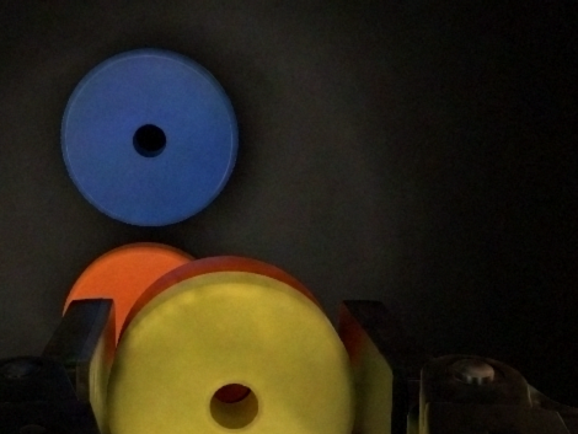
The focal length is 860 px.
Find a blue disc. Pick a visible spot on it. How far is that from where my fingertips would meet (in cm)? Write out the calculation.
Where the fingertips would meet: at (225, 355), depth ≈ 14.7 cm
Blue disc: at (205, 139), depth ≈ 18.2 cm
Ahead = object depth − fingertip depth = 18.2 − 14.7 = 3.5 cm
Right of the fingertips ≈ -0.2 cm
Down from the fingertips ≈ -4.0 cm
Distance = √(ahead² + right² + down²) = √(3.5² + (-0.2)² + (-4.0)²) = 5.3 cm
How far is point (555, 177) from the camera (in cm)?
15.4
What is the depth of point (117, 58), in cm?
17.9
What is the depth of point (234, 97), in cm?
19.4
